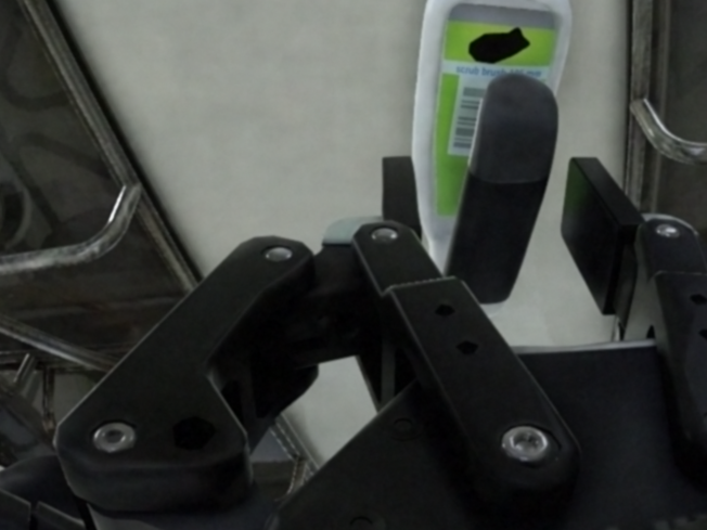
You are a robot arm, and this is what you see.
When you look at this photo, can you tell me which of the two, the point at (516,474) or the point at (540,56), is positioned farther away from the camera that took it? Use a full sentence.
Of the point at (516,474) and the point at (540,56), the one farther from the camera is the point at (540,56).
Depth of the white green brush at (475,76) from the viewer? Measure in cm. Use a full sentence.
From the lens, the white green brush at (475,76) is about 18.1 cm away.
Check if the point at (171,318) is closer to camera than the point at (190,99).
yes
closer one? the point at (213,322) / the point at (16,383)
Use a full sentence.
For the point at (213,322) versus the point at (16,383), closer to the camera is the point at (213,322).
Estimate depth: the point at (514,429). Measure in cm. Use a full sentence.
The point at (514,429) sits 7.6 cm from the camera.
Give me the direct distance from the point at (213,322) to the white green brush at (475,76). Measure in cm. Use a full sentence.
The actual distance between the point at (213,322) and the white green brush at (475,76) is close to 11.1 cm.
